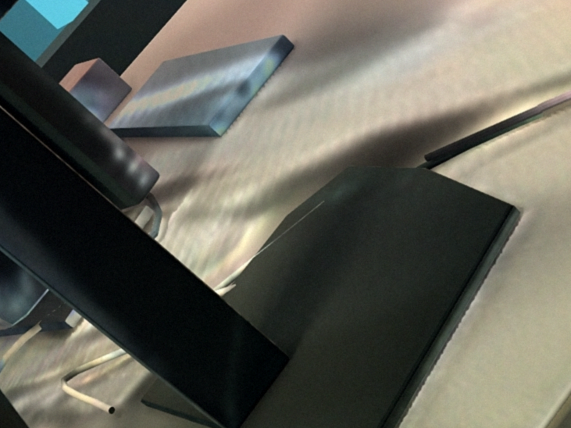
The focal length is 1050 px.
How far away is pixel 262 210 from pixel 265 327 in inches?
8.01

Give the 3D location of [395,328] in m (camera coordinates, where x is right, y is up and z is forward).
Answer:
(0.063, -0.066, 0.608)

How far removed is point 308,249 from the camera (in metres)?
0.768

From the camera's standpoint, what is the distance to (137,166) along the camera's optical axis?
3.513ft

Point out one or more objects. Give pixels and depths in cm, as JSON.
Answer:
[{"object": "dark panel", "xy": [396, 251], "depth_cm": 66.9}, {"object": "blue-grey rectangular slab", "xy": [238, 76], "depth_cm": 119.2}]

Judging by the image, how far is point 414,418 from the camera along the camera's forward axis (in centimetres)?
55.5

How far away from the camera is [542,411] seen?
0.488m

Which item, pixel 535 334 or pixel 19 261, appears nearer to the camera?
pixel 535 334

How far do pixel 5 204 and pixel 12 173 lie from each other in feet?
0.059

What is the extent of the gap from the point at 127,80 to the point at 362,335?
4.146 feet

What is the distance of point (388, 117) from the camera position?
2.796 feet

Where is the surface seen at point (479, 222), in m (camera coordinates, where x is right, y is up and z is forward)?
(0.114, -0.005, 0.618)

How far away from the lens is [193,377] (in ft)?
2.121

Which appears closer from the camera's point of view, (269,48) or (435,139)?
(435,139)

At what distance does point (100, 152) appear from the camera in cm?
104.9

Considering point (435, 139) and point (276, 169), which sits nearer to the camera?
point (435, 139)

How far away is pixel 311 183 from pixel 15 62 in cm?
33.8

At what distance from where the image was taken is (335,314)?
2.203 ft
